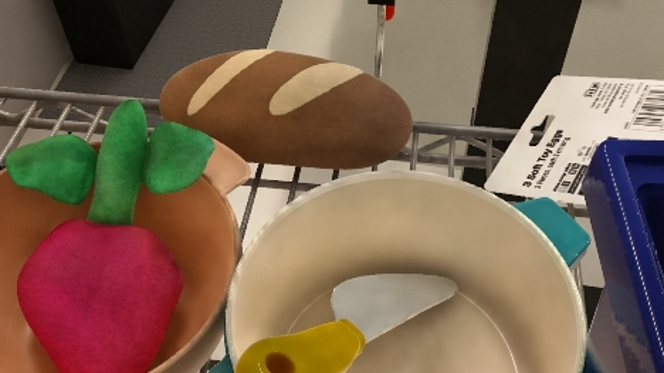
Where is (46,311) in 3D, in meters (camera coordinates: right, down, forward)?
(-0.108, 0.047, 0.267)

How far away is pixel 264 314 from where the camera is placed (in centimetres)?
29.1

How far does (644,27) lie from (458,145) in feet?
2.009

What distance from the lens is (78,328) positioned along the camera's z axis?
0.265 meters

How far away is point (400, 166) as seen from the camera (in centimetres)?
135.4

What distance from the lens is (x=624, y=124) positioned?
1.146ft

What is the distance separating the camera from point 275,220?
268 mm

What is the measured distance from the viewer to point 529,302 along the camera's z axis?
0.927ft

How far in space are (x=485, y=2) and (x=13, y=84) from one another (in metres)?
1.087

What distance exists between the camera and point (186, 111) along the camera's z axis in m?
0.349

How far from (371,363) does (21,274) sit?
0.473ft

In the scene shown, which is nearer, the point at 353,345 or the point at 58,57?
the point at 353,345

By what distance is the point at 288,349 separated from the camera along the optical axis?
22.1cm

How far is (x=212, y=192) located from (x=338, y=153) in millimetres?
70

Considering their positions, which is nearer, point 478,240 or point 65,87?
point 478,240

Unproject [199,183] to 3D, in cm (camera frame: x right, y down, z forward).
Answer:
(-5.7, -0.1, 30.2)

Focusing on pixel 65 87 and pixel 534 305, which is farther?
pixel 65 87

